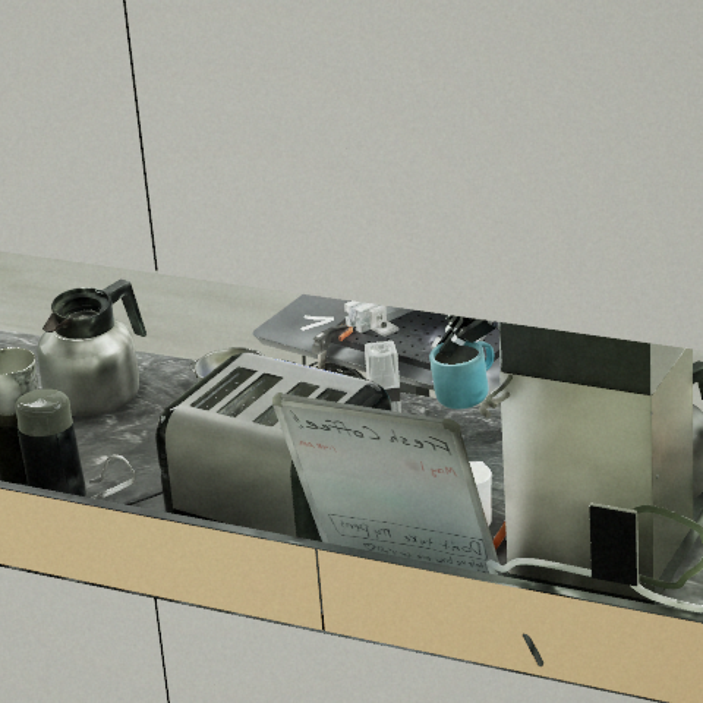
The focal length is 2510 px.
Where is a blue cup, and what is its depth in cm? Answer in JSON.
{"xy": [450, 374], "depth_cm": 389.2}
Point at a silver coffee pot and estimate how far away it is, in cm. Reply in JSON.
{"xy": [104, 374], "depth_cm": 407.0}
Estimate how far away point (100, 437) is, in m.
4.04
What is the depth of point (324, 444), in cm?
344.9
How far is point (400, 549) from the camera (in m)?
3.57
